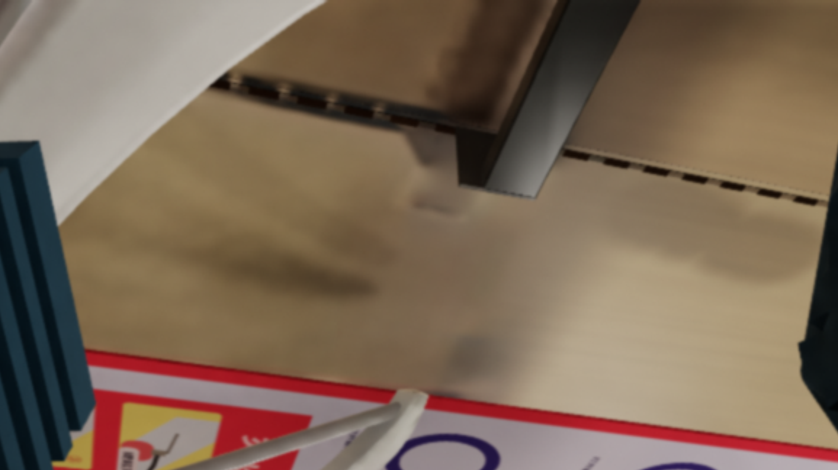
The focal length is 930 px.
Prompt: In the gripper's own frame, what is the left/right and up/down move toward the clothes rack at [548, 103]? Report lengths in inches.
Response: right: 2 in; down: 3 in

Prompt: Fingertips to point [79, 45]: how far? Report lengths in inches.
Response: 3 in

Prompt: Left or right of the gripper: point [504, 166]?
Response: right

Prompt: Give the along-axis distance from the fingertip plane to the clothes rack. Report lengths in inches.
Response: 14 in

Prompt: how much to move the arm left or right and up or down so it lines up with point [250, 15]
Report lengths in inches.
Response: left: 1 in; up: 0 in

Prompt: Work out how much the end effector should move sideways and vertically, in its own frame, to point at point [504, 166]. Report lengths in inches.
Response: right: 2 in; down: 5 in

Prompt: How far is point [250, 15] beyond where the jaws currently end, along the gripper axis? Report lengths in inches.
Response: 2 in

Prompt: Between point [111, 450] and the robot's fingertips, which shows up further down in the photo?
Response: point [111, 450]

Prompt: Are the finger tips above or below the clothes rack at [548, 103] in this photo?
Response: below

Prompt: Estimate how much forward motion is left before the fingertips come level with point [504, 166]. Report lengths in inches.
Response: 15 in

